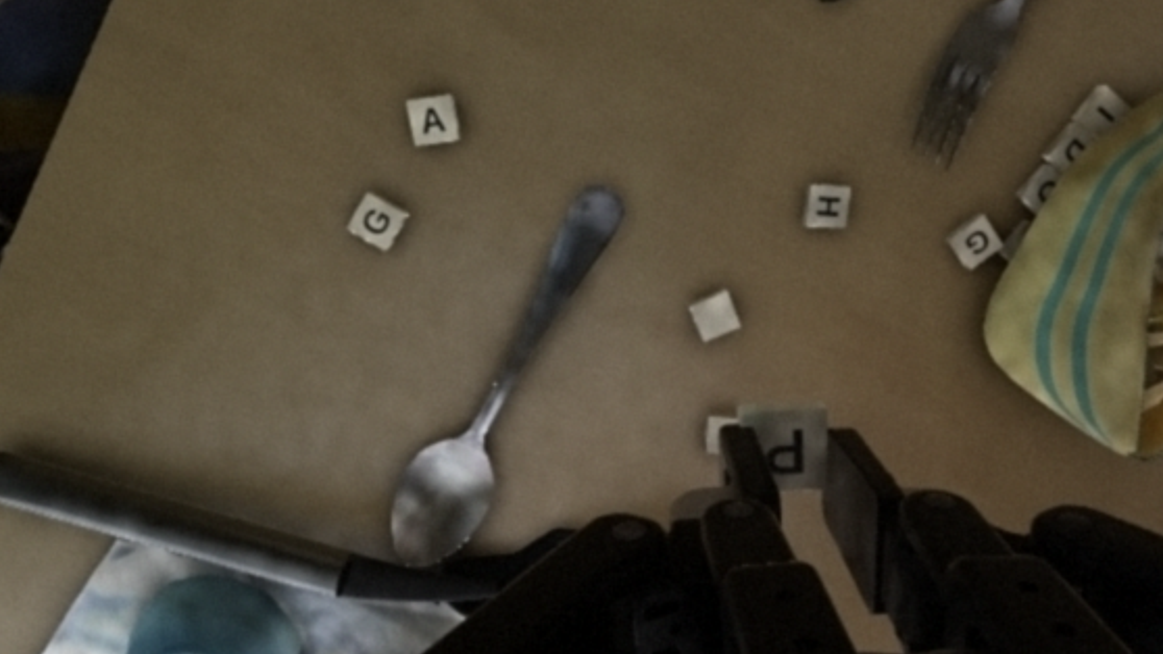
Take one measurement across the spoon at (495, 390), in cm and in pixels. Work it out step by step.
Physical size ≈ 19.6 cm
Edges: (408, 565), (598, 185)
Size in pixels = √((598 − 408)² + (565 − 185)²) = 425 px
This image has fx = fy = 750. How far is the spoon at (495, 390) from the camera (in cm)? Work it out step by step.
Distance = focal length × physical size / size in pixels = 750 × 19.6 / 425 = 34.6 cm
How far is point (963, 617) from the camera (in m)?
0.10
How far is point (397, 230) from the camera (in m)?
0.33
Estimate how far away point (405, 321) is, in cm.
34.1
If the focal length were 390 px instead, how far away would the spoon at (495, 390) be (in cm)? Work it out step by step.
Distance = focal length × physical size / size in pixels = 390 × 19.6 / 425 = 18.0 cm
